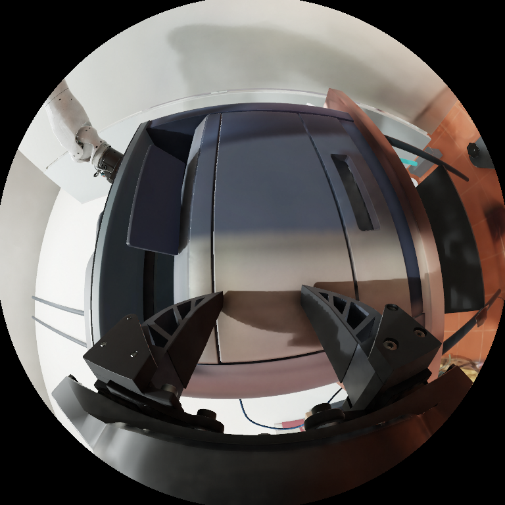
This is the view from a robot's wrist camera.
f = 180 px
Question: How far should you strafe to line up with point 192,248?
Options: left: 2 in | right: 2 in
Answer: left: 2 in

Question: What distance is point 158,170 from the camera at?
Options: 6 in | 12 in
Answer: 6 in

Question: What planar move lines the claw up with point 158,170, no forward motion?
Options: right: 4 in, up: 4 in | left: 4 in, down: 4 in | right: 4 in, down: 4 in | left: 4 in, up: 4 in
Answer: left: 4 in, up: 4 in

Question: How far off is point 222,206 from the hand's fingertips?
Options: 3 in | 1 in | 2 in
Answer: 3 in

